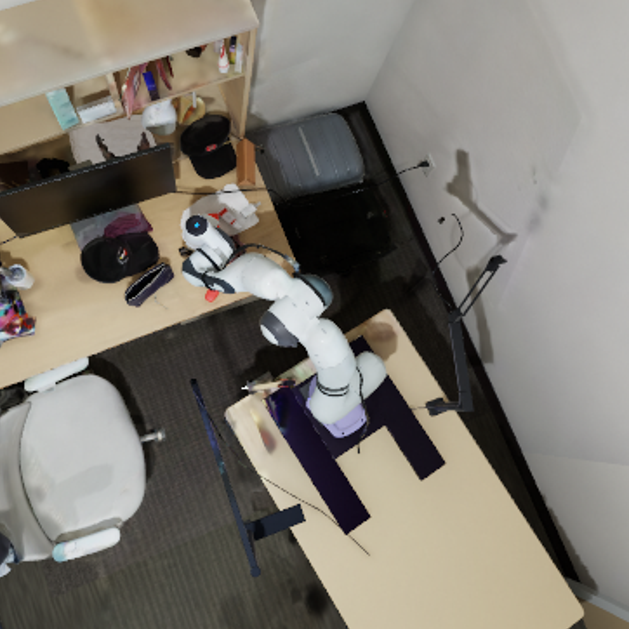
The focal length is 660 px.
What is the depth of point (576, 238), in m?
2.03
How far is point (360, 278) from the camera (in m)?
3.16
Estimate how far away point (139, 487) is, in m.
2.46
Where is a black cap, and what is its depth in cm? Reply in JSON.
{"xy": [207, 152], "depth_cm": 240.1}
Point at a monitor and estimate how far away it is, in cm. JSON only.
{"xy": [129, 181], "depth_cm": 201.4}
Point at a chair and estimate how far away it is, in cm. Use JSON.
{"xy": [51, 470], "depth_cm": 241.6}
